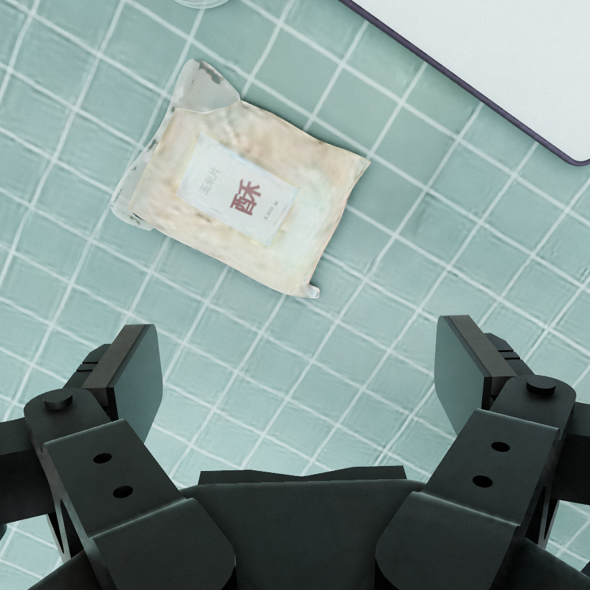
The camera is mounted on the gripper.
So how much further back is pixel (404, 75) than pixel (424, 559), then?
Answer: 0.337 m
How far is pixel (419, 349) located from pixel (424, 559)?
Answer: 0.407 m
Pixel (53, 552) is how far from pixel (184, 172)?
Answer: 0.363 m
Please tell me the depth of pixel (39, 29) as seen from the camera.
Answer: 0.388 m
If I drew a straight line from pixel (404, 75) to pixel (39, 29), how long would it be?
Answer: 0.238 m
